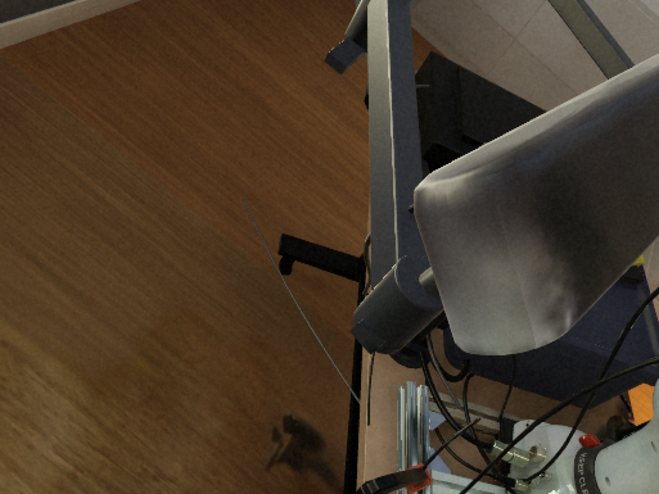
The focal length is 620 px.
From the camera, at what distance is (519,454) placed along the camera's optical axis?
884mm

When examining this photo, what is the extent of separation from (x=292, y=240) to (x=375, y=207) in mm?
1681

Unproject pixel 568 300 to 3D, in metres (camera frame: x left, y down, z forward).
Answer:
(-0.054, 0.012, 0.136)

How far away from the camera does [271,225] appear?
2168 millimetres

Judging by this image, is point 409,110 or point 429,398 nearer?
point 409,110

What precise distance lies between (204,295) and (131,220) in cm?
31.6

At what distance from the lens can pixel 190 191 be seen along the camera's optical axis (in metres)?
2.099

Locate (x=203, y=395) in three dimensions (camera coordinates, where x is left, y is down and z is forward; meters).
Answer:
(0.337, 0.405, 1.657)

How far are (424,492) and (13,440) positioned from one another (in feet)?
3.326

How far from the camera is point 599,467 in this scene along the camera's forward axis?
31.02 inches

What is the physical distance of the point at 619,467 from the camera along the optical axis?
0.755 metres

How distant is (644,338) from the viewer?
1.080m

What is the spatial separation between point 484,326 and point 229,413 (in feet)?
5.282

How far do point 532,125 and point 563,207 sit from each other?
3.7 cm

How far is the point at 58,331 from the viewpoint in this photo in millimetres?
1601

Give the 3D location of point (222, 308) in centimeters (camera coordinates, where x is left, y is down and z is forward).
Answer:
(31.3, 19.0, 186.4)

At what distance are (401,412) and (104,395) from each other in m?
0.913

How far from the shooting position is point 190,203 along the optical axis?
6.783ft

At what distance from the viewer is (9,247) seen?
169.5 cm
